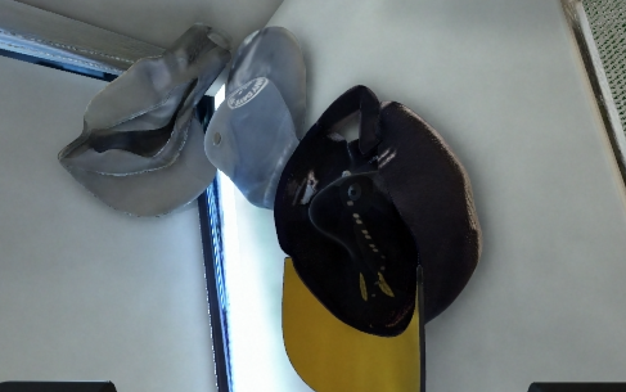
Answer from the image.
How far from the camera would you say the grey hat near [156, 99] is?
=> 361 mm.
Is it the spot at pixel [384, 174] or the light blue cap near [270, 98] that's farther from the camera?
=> The light blue cap near [270, 98].
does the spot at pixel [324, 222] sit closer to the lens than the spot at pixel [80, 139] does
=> Yes.
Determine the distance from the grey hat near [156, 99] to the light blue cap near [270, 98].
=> 158 mm.
